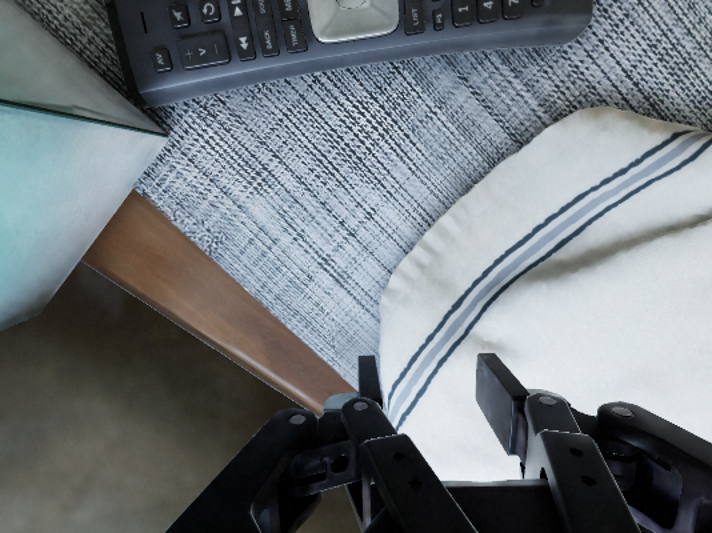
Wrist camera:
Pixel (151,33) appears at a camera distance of 15.8 cm.
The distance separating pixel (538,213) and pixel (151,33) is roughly 18.1 cm.
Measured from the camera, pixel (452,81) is 18.7 cm away.
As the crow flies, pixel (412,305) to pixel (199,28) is 14.7 cm.
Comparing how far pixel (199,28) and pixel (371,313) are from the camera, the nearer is pixel (199,28).
